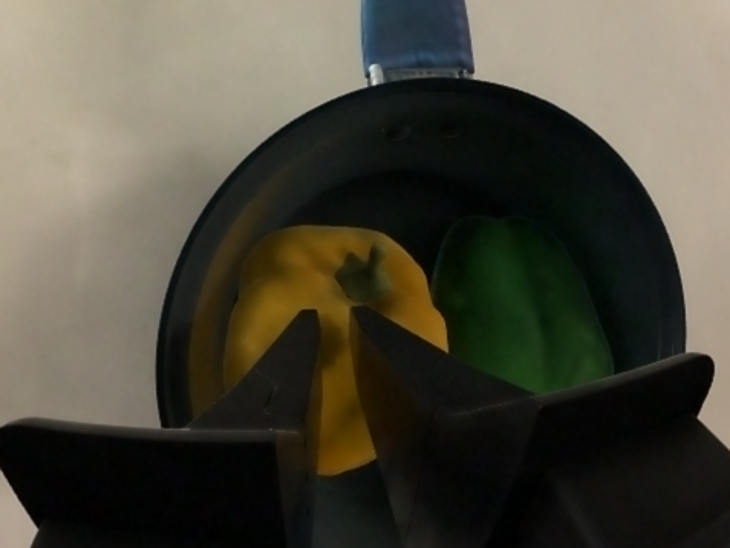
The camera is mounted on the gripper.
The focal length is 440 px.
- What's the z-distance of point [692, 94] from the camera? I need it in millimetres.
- Roughly 246 millimetres.
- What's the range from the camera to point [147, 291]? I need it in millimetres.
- Roughly 184 millimetres.
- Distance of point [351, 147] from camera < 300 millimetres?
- Yes.
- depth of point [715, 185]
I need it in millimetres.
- Roughly 244 millimetres.
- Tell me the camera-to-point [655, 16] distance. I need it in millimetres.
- Roughly 246 millimetres.
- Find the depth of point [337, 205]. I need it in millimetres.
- Roughly 196 millimetres.
